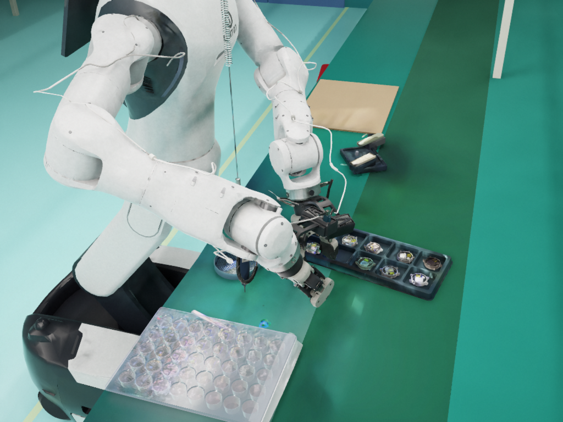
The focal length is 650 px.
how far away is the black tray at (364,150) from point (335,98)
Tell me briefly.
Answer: My estimate is 1.3 ft.
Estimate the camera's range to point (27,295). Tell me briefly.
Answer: Depth: 8.3 ft.
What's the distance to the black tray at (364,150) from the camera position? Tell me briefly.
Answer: 6.5 ft, roughly.
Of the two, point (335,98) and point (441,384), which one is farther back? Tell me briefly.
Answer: Farther: point (335,98)
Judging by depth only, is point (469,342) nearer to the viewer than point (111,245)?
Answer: yes
